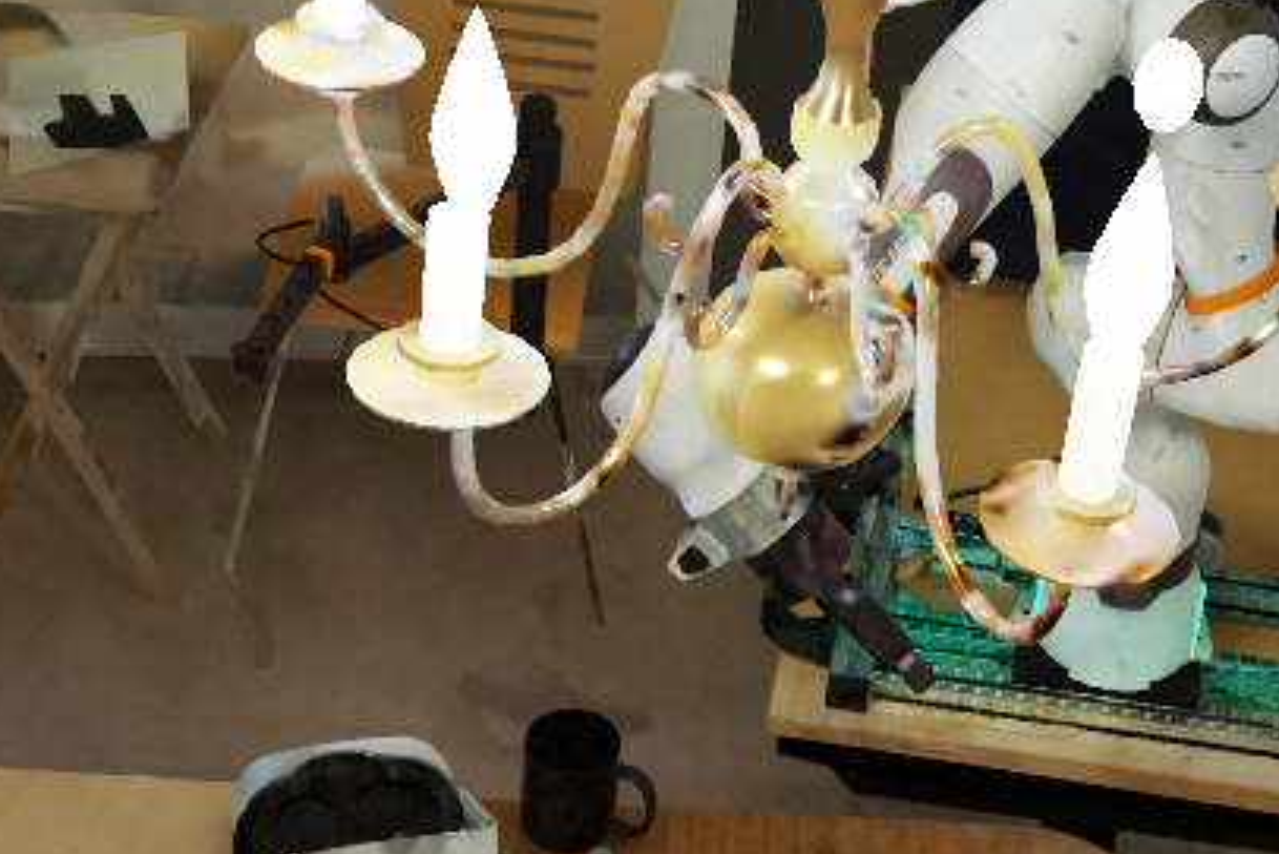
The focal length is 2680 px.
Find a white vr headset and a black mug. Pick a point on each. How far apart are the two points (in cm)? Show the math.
White vr headset: at (398, 786), depth ≈ 223.5 cm
Black mug: at (565, 773), depth ≈ 223.5 cm
Difference across the image ≈ 14.0 cm
Depth difference = 223.5 - 223.5 = 0.0 cm
Total distance = sqrt(difference across the image^2 + depth difference^2) = sqrt(14.0^2 + 0.0^2) = 14.0 cm
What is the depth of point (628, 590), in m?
3.820
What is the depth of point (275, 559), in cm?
377.4
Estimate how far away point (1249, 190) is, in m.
2.125
